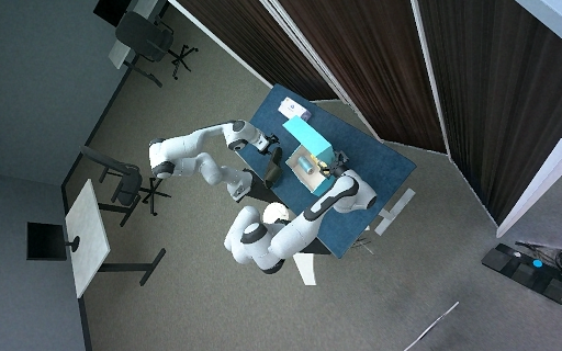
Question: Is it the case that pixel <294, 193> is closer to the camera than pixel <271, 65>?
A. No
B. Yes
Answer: B

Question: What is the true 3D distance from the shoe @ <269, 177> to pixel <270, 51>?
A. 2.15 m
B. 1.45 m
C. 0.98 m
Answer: C

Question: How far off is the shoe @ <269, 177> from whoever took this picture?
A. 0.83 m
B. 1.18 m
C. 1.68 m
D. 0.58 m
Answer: C

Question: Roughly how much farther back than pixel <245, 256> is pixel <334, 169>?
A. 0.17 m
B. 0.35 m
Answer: A

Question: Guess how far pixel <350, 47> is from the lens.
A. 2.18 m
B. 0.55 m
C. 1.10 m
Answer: C

